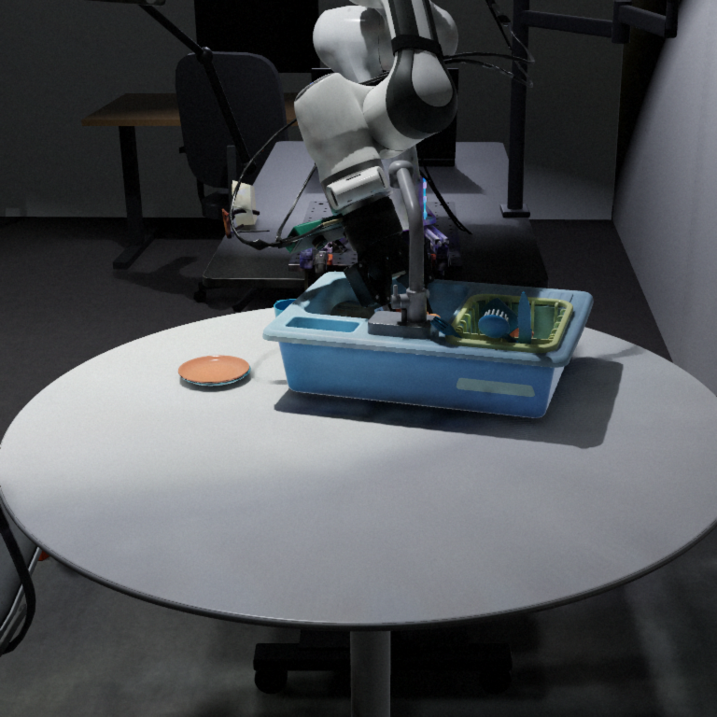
far object the spot at pixel column 104, row 588 vs the yellow green dish rack @ column 536, row 346: The spot at pixel column 104, row 588
the spot at pixel column 690, row 642 to the blue flat utensil @ column 523, row 317 dist: 1.70 m
measured distance the spot at pixel column 699, row 583 to the yellow green dish rack @ column 536, row 346: 1.88 m
